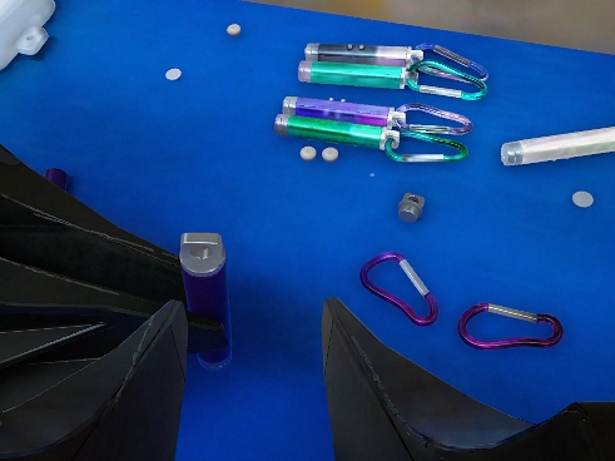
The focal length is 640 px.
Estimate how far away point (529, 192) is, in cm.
33.8
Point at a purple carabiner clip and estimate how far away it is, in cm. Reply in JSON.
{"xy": [415, 317], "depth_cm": 30.4}
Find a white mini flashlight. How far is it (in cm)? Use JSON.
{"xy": [579, 148], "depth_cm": 33.6}
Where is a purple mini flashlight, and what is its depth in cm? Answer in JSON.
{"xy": [208, 305], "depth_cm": 18.6}
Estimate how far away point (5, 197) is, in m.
0.170
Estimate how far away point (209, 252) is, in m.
0.174
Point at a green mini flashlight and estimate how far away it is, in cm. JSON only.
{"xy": [362, 135], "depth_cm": 35.6}
